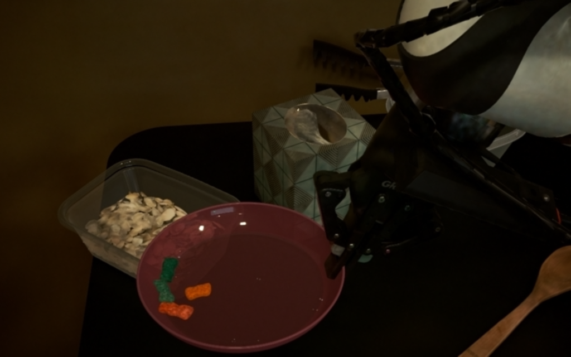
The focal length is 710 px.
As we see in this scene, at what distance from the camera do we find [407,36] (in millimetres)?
322

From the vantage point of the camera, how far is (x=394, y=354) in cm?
74.4

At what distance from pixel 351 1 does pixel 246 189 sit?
292mm

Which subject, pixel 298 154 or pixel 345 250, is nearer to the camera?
pixel 345 250

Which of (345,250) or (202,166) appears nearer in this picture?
(345,250)

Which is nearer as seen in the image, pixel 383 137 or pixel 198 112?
pixel 383 137

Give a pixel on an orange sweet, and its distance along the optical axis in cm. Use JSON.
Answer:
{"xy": [198, 289], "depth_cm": 63.9}

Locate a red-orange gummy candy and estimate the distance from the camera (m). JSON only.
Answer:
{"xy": [185, 314], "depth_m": 0.616}

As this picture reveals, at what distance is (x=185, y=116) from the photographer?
3.502 feet

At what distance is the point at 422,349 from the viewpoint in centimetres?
74.9

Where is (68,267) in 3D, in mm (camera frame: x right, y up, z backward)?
(-381, -156, -1252)

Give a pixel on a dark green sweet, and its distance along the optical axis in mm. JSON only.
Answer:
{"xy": [170, 268], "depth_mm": 662}

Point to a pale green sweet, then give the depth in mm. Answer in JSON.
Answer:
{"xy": [164, 294], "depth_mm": 636}

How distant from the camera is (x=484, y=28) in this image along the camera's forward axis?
0.369 meters

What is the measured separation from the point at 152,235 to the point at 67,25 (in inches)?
12.67

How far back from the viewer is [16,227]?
1180 millimetres

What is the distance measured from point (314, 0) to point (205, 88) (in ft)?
0.672

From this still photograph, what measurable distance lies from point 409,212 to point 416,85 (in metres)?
0.205

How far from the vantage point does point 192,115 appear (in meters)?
1.067

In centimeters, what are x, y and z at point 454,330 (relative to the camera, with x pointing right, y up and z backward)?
(18.1, -16.3, -76.7)

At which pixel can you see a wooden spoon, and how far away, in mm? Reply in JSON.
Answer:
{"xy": [559, 269], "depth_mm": 825}

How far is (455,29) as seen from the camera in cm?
38.0
